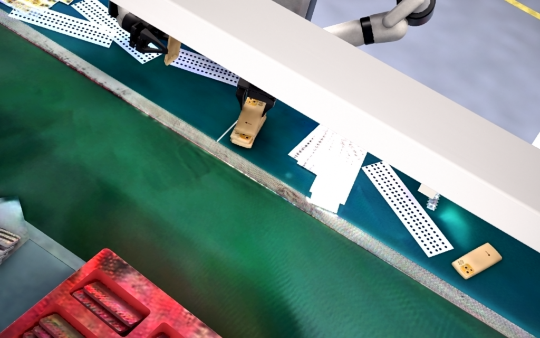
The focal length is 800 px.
* **the reddish rectangular blocks at pixel x=112, y=311 depth from viewpoint:** 1.53 metres
* **the white dot sheet at pixel x=60, y=22 z distance from camera:** 2.20 metres
* **distance camera to the white strips at pixel x=333, y=187:** 2.00 metres
* **the reddish rectangular blocks at pixel x=112, y=311 maximum length:** 0.12 metres
